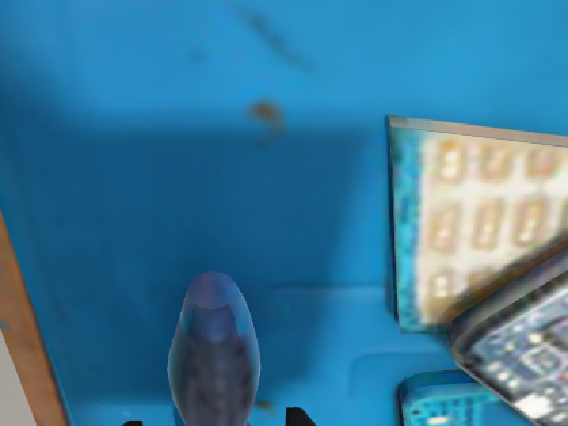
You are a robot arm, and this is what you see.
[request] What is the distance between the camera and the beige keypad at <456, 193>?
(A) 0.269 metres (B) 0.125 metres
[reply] B
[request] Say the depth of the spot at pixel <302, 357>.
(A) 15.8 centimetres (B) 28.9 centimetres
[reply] A
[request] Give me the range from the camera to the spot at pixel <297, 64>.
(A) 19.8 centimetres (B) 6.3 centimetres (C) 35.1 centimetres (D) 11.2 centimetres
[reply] D
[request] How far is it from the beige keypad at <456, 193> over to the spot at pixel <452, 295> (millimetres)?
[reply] 24 millimetres
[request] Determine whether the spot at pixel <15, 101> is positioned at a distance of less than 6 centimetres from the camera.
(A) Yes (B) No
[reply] B
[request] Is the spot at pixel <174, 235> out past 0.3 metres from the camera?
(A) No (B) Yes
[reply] A
